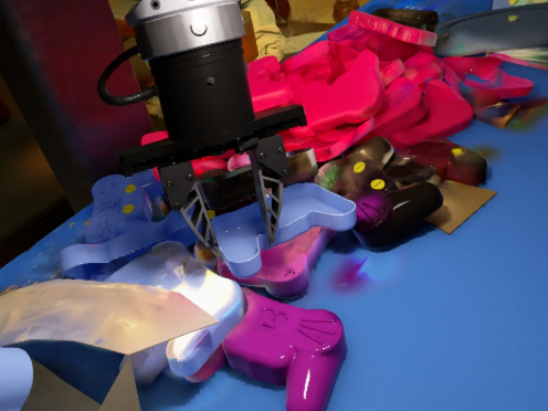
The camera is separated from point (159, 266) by 0.458 m.
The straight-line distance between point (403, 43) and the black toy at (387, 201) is 0.339 m.
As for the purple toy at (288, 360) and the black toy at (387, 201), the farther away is the black toy.
